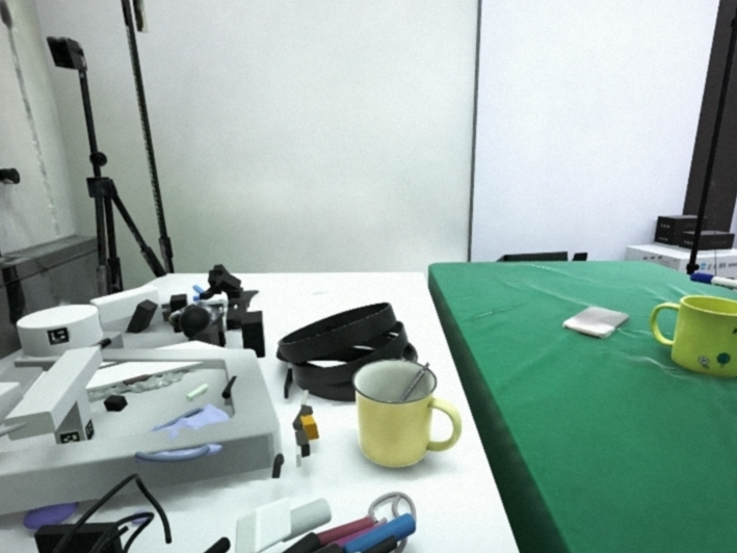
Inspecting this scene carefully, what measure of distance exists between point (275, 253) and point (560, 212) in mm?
1448

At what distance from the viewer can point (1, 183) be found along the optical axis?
1306 mm

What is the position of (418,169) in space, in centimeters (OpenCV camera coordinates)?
(23.5, -50.4, 188.5)

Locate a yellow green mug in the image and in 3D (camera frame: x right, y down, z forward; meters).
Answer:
[717, 344], at (0.487, 0.095, 0.557)

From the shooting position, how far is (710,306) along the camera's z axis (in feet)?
2.024

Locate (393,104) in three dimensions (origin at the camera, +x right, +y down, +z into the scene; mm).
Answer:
(112, -775, 1793)

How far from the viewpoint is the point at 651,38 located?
6.192 feet

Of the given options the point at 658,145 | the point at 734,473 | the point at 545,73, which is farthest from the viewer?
the point at 658,145

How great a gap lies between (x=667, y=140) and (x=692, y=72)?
0.334 meters

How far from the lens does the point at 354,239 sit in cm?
192.6

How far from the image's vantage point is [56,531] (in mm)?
332

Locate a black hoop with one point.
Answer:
[325, 343]

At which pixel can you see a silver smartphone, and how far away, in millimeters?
[596,316], 777 millimeters

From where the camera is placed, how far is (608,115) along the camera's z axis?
1.954 metres

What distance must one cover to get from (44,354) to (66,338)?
35 millimetres

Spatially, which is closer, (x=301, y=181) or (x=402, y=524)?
(x=402, y=524)

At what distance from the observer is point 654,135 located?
79.41 inches

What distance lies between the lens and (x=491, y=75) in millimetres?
1821

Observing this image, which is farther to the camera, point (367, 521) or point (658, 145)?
point (658, 145)

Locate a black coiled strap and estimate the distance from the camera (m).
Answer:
[341, 394], 0.569 m

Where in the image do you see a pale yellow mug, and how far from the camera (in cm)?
(382,418), 42.6 cm

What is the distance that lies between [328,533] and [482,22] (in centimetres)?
202.5
